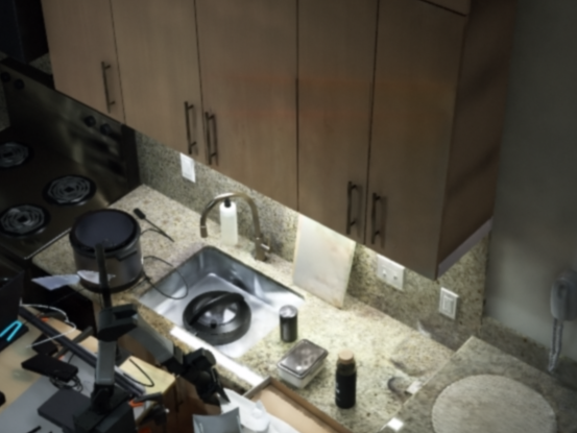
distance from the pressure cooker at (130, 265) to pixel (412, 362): 1.1 m
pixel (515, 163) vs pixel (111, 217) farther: Pixel (111, 217)
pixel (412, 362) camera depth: 4.3 m
